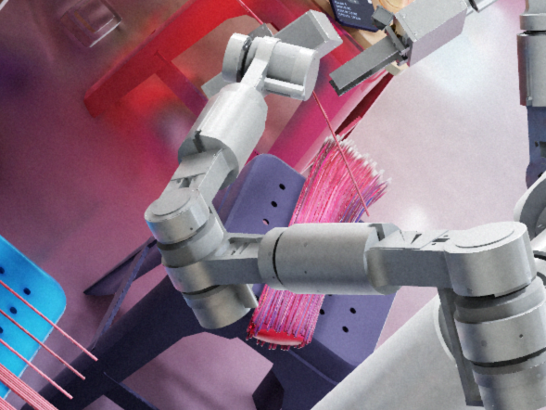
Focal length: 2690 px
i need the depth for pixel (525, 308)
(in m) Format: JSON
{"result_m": 2.61}

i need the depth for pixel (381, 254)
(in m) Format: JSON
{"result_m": 2.69}

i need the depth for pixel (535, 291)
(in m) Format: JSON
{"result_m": 2.61}

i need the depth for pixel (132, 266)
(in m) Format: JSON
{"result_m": 3.96}

